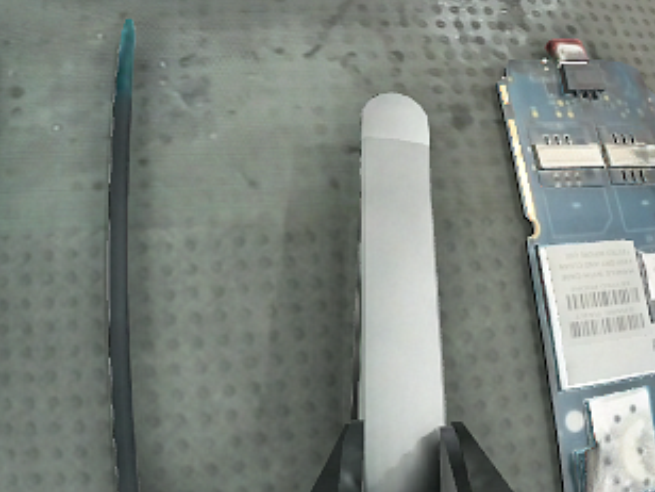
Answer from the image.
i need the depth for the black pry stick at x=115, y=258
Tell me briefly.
The black pry stick at x=115, y=258 sits about 0.113 meters away.
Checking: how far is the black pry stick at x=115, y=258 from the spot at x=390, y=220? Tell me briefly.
0.050 meters or so.
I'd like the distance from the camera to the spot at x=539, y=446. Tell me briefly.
Looks like 0.117 meters.
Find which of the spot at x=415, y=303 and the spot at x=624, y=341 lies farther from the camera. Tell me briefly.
The spot at x=624, y=341 is more distant.
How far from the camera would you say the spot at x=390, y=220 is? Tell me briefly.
Looks like 0.101 meters.
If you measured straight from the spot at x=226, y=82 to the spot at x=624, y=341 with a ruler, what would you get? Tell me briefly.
It comes to 0.100 meters.
